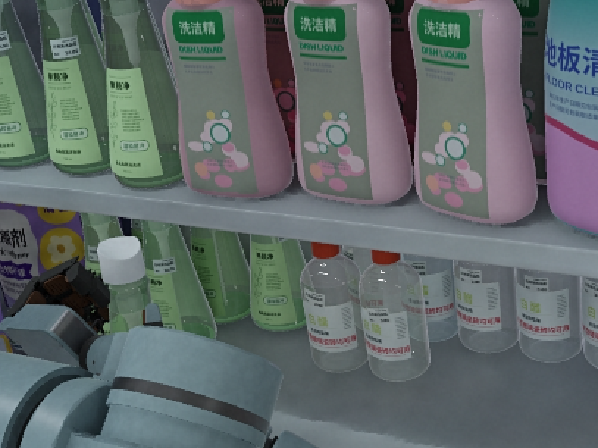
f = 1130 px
distance from camera to the pink bottle at pixel column 244, row 157 (mm) = 1000
camera-nearest of the green bottle at pixel column 2, row 113 and the surface at column 216, row 397 = surface at column 216, row 397
the pink bottle at pixel column 244, row 157 ↔ the green bottle at pixel column 2, row 113 distance (mm) = 302
distance from camera to the surface at column 494, row 304 (mm) = 1258
the surface at column 494, row 304 distance from the surface at column 16, row 319 (mm) = 537
far object the surface at column 15, row 3 vs the surface at column 334, row 320 = surface at column 15, row 3
farther item, the surface at column 80, row 266 vs the surface at column 146, row 426 = surface at column 80, row 266
